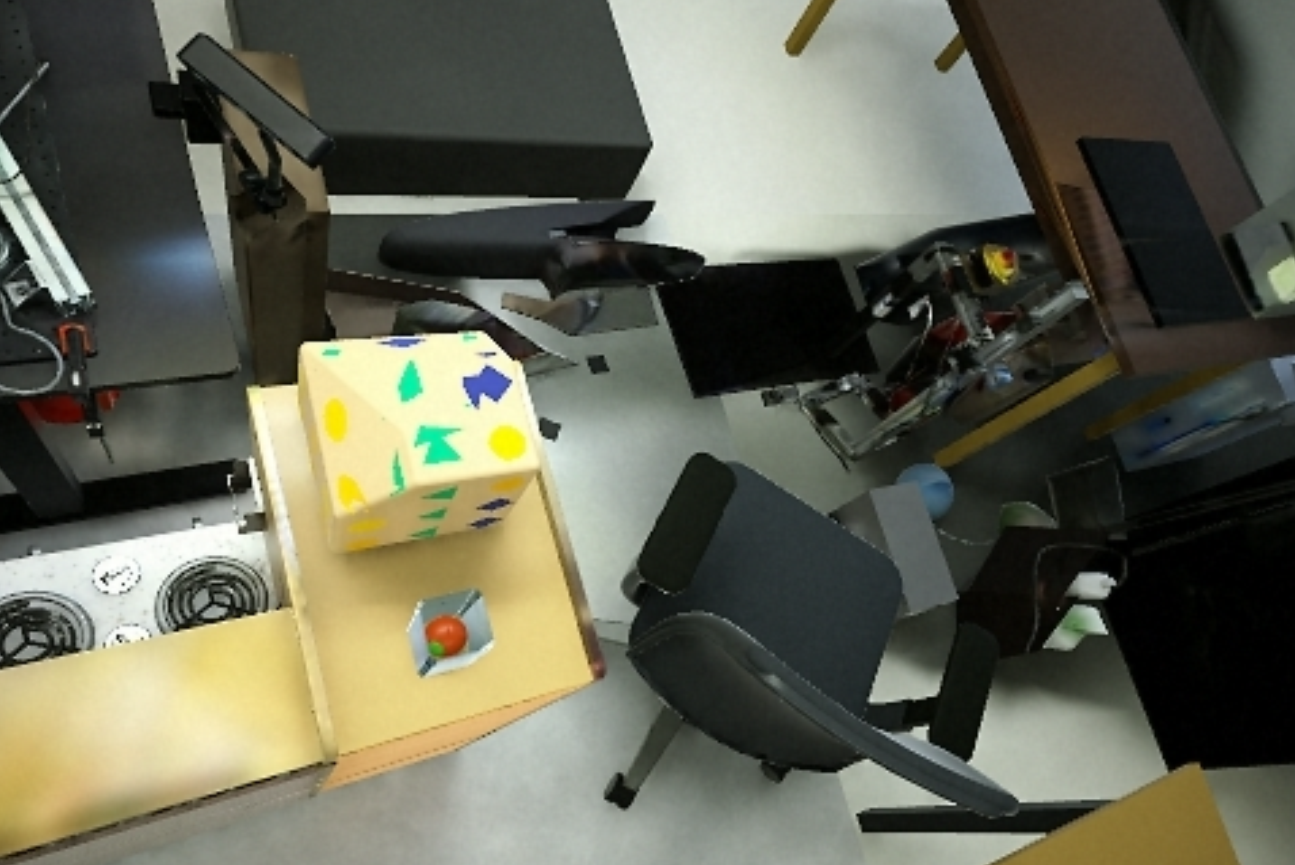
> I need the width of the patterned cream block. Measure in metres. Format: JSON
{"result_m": 0.20}
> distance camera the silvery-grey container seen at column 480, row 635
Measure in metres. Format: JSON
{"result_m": 0.85}
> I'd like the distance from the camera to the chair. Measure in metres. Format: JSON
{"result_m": 1.68}
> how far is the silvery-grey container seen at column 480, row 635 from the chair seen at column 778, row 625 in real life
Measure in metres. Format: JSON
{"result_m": 0.89}
